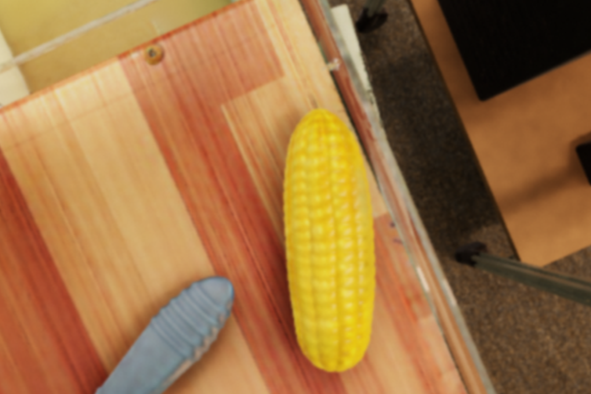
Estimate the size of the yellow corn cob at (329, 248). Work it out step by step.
Physical size ≈ 9.3 cm
Edge pixels: (322, 109), (337, 371)
Size in pixels = √((337 − 322)² + (371 − 109)²) = 262 px
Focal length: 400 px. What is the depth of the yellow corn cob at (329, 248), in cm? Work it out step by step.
Distance from the camera = focal length × physical size / size in pixels = 400 × 9.3 / 262 = 14.2 cm
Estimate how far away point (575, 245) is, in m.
0.53
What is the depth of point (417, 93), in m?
0.68
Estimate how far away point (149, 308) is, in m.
0.17
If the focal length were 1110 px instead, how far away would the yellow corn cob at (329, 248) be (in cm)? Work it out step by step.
Distance from the camera = focal length × physical size / size in pixels = 1110 × 9.3 / 262 = 39.4 cm
